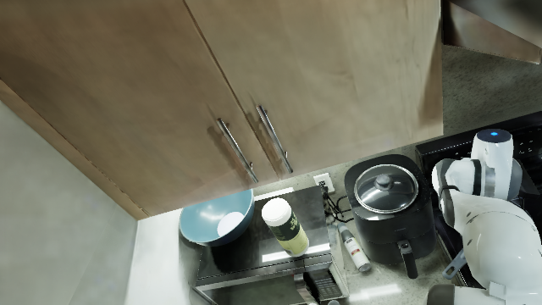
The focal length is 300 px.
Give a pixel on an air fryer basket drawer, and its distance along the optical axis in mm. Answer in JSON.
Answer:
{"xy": [409, 253], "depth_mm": 961}

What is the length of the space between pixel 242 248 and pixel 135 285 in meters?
0.360

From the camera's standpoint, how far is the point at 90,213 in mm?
753

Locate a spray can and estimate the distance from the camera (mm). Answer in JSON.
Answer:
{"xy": [345, 235], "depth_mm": 1202}

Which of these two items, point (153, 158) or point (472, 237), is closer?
point (472, 237)

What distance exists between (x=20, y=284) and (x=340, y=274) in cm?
85.2

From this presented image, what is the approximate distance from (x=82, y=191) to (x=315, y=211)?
709 millimetres

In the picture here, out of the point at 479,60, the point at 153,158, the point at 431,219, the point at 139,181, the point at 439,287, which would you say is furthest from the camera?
the point at 431,219

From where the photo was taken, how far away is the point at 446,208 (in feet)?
2.045

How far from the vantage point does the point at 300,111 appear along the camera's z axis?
2.141 feet

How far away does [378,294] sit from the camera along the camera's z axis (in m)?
1.054

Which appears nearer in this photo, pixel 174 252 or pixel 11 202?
pixel 11 202

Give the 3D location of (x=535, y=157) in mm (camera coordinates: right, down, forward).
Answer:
(844, 15, 959)

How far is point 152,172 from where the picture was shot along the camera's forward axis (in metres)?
0.768

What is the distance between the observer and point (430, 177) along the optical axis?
1.021 m

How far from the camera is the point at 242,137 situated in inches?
27.47

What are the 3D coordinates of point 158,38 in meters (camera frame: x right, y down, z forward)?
(-0.204, -0.207, 0.546)

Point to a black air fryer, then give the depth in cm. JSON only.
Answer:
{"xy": [392, 227], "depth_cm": 95.5}

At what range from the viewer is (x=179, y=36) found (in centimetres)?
54.4

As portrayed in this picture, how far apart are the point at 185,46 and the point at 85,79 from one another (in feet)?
0.721
